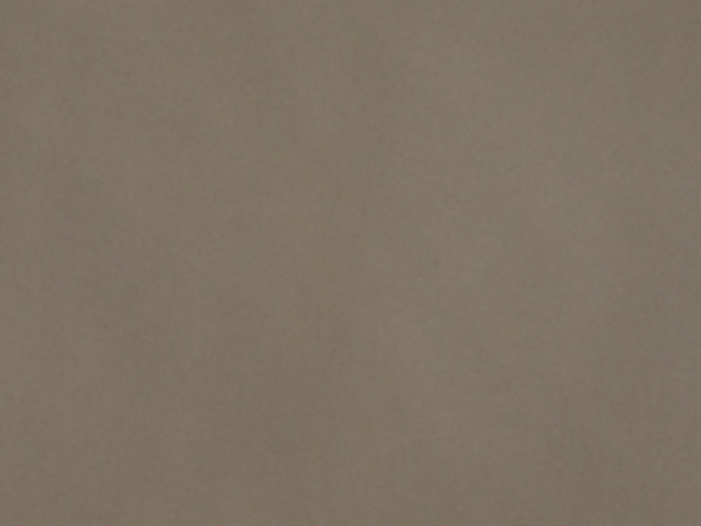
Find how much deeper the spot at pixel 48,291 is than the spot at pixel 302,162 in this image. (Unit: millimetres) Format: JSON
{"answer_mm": 48}
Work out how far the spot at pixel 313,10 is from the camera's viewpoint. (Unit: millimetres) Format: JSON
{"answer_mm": 250}
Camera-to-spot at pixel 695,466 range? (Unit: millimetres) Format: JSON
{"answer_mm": 267}
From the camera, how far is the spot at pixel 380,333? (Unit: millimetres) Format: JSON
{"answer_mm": 282}
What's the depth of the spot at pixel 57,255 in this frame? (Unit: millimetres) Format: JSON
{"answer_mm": 309}
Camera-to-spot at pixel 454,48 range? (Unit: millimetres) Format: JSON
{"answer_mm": 243}
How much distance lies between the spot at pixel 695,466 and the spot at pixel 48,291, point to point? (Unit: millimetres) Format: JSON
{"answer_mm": 120}
